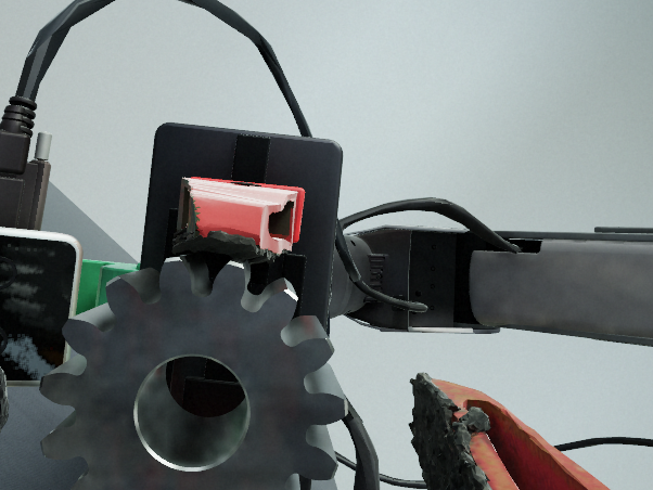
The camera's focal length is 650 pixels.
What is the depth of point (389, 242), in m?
0.51
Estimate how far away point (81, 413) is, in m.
0.09
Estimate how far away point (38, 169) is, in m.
0.18
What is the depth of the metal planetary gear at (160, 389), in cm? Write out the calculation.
Physical size ≈ 4.2 cm
Endpoints: (39, 389), (341, 389)
Size in the image = 341 - 39 = 302 px
Distance from the camera = focal length * physical size / size in the image = 650 * 4.2 / 302 = 9.0 cm
